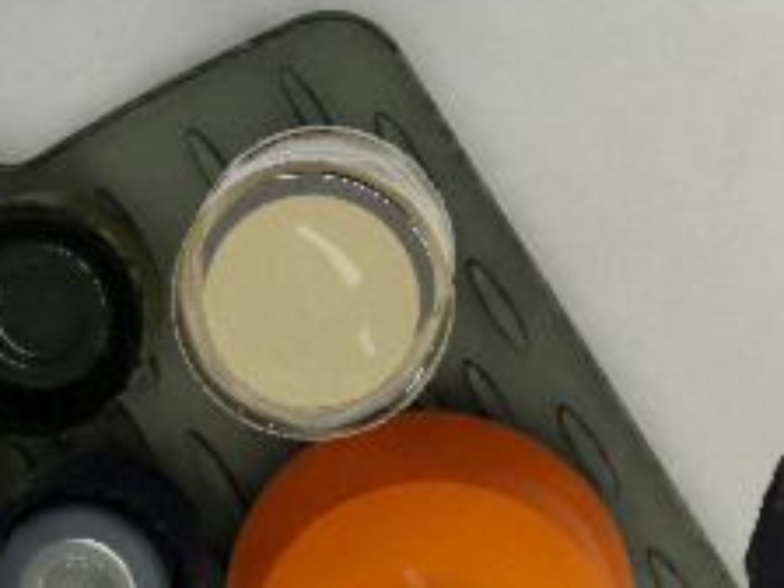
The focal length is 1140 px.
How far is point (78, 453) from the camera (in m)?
0.33
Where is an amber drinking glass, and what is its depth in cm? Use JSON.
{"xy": [330, 309], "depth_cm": 25.3}
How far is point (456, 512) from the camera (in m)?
0.29
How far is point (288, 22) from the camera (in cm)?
31.9
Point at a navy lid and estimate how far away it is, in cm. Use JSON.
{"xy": [71, 530], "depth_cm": 30.9}
